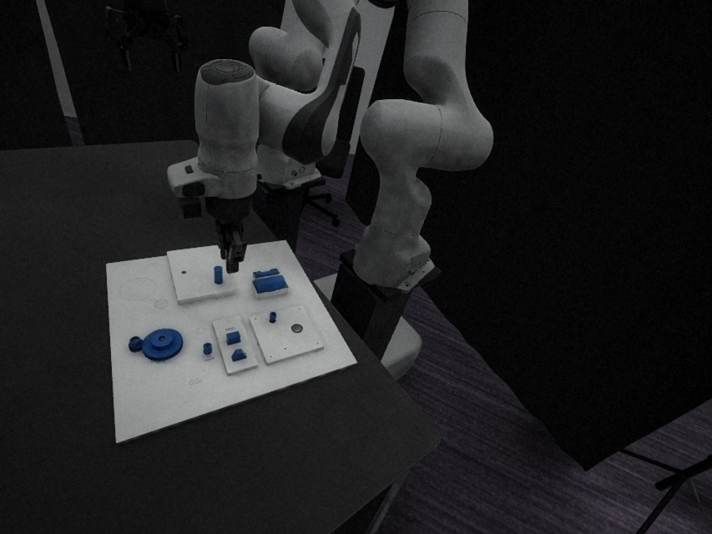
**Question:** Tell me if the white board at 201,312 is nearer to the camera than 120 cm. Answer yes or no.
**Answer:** yes

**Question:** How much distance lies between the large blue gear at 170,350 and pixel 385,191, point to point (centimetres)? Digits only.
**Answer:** 49

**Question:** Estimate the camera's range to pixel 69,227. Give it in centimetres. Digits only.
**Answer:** 77

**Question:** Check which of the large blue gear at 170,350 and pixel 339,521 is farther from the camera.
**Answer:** large blue gear at 170,350

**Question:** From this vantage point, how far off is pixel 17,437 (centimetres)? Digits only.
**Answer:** 46

